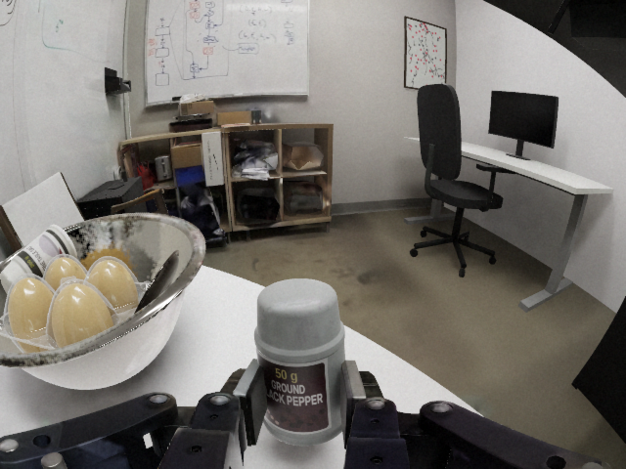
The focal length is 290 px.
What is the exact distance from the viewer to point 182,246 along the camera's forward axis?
0.705 ft

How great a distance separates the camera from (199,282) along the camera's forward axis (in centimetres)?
27.7

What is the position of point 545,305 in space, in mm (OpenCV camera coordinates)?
(1372, 419, 1278)

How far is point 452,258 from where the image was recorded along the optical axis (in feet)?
6.007

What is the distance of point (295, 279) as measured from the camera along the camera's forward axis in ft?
0.384

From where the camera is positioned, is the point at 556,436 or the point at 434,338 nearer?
the point at 556,436

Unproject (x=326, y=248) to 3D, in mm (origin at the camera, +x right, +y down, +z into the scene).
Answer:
(90, 97, 1967)

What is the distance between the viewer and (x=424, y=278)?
160.8 cm

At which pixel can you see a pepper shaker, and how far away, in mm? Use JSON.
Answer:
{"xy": [290, 310], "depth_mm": 96}

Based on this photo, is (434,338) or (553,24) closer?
(553,24)

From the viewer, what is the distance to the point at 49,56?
640 millimetres

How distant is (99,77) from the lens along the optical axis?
1.140 metres

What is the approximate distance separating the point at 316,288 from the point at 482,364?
124.2 cm

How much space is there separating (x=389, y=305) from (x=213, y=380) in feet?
4.364

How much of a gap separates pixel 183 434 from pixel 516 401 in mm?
1244

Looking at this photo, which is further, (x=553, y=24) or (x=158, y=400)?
(x=553, y=24)

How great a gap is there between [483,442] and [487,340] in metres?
1.384

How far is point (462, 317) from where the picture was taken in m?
1.274
